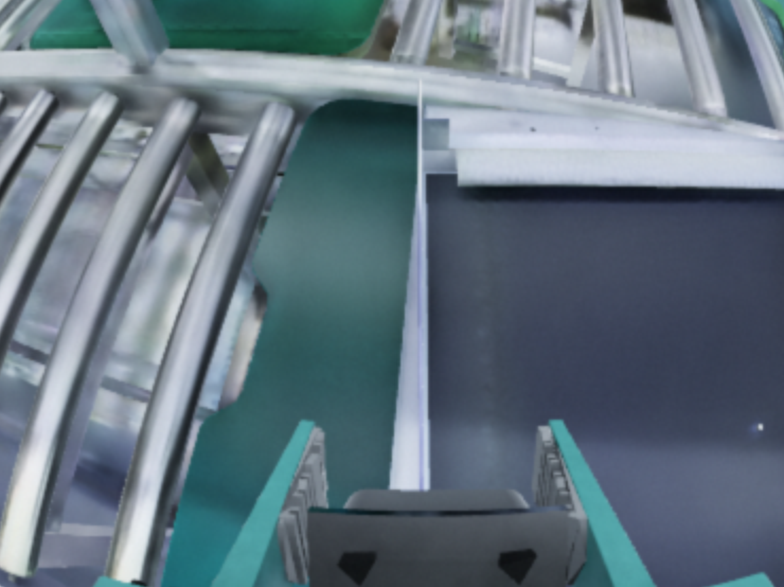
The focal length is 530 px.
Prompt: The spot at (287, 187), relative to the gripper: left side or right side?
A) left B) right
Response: A)

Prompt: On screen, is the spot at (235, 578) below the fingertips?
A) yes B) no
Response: A)

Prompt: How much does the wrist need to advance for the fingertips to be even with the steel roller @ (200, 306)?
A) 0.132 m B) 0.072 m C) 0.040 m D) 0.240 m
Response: D)

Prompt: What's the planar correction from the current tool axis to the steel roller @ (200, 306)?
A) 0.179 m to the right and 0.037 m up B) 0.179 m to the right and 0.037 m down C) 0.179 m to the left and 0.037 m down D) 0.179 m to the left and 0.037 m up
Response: C)

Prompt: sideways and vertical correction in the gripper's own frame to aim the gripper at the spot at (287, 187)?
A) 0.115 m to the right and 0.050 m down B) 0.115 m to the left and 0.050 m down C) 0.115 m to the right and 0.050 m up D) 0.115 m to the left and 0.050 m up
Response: D)

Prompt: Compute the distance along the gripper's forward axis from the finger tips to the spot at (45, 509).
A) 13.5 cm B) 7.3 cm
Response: A)

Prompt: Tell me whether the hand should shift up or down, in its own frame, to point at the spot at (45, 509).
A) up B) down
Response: B)

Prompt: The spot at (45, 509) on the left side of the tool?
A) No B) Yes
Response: B)

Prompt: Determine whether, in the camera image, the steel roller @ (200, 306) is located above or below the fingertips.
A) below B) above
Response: B)

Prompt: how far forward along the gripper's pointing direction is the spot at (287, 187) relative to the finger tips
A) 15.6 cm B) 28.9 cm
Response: B)

